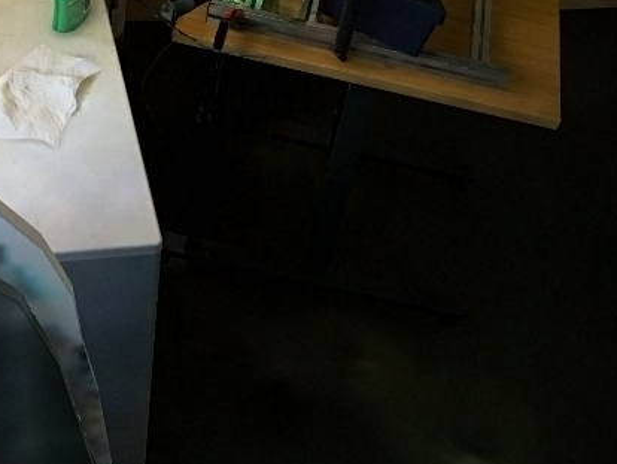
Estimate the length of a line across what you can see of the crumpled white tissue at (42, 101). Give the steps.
Real span ≈ 16.1 cm
Opposite edges: (0, 77), (69, 116)
Apparent span = sqrt((69 - 0)^2 + (116 - 77)^2) = 79 px
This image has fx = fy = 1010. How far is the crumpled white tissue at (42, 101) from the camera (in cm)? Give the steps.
Distance = focal length * real span / apparent span = 1010 * 16.1 / 79 = 205.8 cm
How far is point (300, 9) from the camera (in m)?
2.360
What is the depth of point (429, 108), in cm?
363.0
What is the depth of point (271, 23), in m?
2.312
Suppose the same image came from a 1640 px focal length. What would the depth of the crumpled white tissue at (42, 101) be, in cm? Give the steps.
Distance = focal length * real span / apparent span = 1640 * 16.1 / 79 = 334.2 cm
